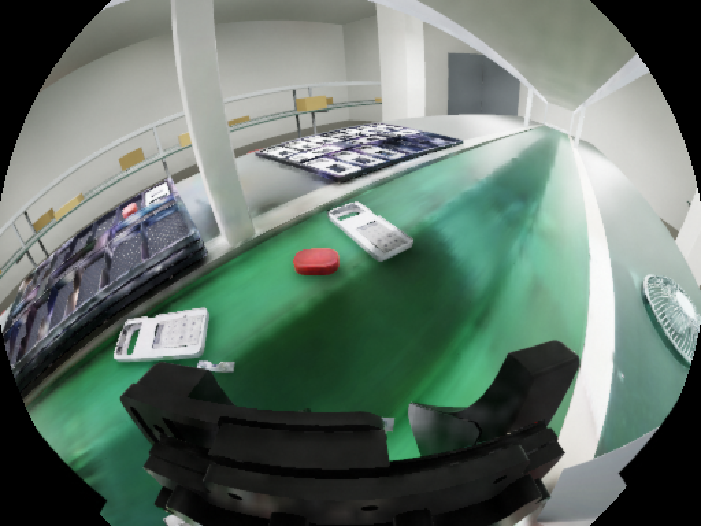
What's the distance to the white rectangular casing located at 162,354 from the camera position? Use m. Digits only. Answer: 0.189
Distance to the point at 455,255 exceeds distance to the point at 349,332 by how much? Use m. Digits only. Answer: 0.077
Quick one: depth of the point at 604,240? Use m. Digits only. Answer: 0.317
